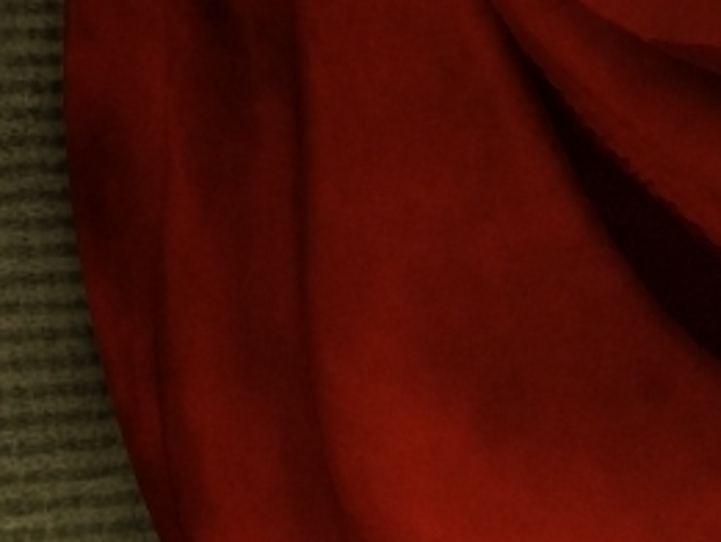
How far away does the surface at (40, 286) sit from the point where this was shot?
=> roughly 109.4 cm
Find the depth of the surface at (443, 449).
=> roughly 97.8 cm
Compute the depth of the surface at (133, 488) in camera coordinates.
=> roughly 110.4 cm
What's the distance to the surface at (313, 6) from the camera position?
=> roughly 98.8 cm
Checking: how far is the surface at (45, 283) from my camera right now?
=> roughly 109.5 cm
